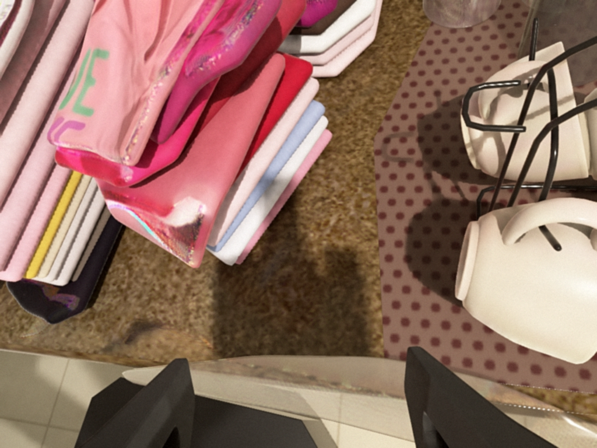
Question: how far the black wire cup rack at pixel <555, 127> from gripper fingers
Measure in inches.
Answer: 5.8 in

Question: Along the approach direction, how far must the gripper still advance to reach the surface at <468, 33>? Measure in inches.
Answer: 14.8 in

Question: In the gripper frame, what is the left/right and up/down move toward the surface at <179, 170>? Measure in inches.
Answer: Left: 2.7 in, then down: 0.5 in

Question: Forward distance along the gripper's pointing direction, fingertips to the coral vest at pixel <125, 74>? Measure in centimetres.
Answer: 18.4 cm

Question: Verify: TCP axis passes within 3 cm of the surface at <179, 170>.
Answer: No

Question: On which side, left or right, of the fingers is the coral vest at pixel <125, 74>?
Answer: Left

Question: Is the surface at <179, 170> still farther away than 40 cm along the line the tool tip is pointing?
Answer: No

